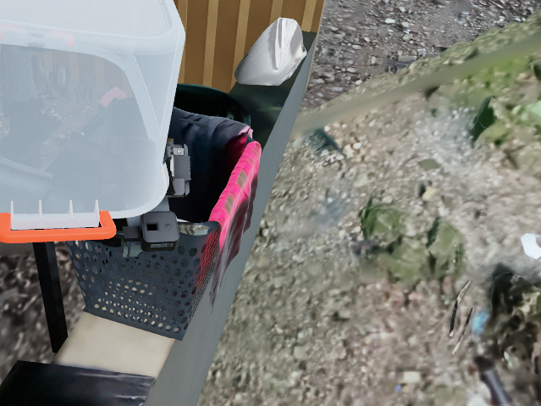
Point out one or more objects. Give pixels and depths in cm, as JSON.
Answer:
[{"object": "grey plastic laundry basket", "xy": [198, 235], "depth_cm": 92.2}, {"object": "bright pink cloth", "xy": [232, 221], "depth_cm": 108.5}]

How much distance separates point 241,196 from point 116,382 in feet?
1.467

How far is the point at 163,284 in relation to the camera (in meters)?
1.061

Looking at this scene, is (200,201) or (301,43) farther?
(301,43)

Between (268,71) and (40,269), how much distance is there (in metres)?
1.050

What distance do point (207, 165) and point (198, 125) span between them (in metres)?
0.098

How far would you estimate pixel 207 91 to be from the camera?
1.598 meters

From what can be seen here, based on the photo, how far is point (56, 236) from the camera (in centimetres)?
44.4

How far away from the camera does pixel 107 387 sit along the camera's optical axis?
3.482 feet

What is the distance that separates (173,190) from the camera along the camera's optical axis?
0.626 meters

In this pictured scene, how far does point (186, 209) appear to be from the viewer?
1.289m

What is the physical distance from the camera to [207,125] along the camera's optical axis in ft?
3.798

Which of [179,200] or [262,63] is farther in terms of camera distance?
[262,63]

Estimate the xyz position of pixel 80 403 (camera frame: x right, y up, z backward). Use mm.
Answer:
(-363, -383, -1029)

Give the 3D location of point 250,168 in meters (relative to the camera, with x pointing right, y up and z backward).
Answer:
(-0.041, 0.070, -1.079)

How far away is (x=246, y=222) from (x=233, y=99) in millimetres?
468

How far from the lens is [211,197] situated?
1253mm

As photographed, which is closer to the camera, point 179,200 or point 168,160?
point 168,160
